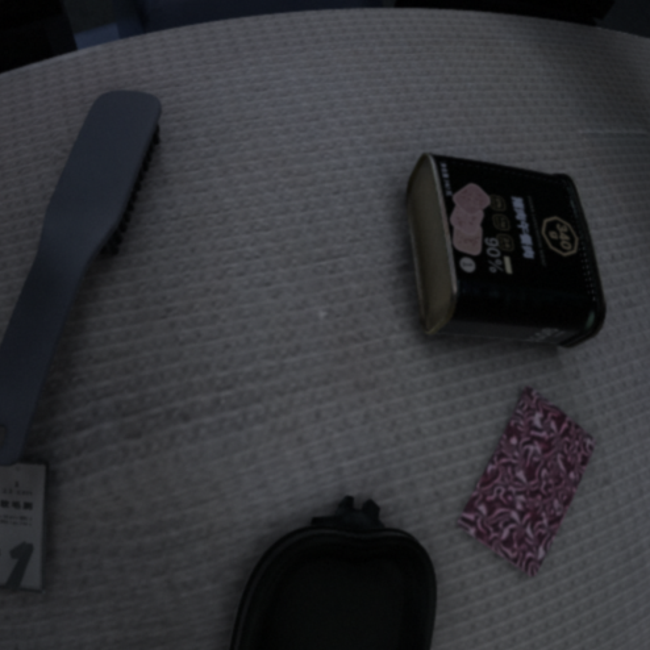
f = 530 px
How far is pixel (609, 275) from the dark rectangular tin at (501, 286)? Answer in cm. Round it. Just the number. 14
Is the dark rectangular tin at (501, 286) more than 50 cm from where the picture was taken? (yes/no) No.
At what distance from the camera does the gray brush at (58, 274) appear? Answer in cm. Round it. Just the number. 22
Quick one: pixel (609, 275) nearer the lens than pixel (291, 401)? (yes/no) No.
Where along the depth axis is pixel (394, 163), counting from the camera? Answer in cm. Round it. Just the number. 32
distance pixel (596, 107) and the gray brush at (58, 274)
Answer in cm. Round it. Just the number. 42
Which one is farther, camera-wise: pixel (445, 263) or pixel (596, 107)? pixel (596, 107)
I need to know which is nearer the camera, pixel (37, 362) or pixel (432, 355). pixel (37, 362)
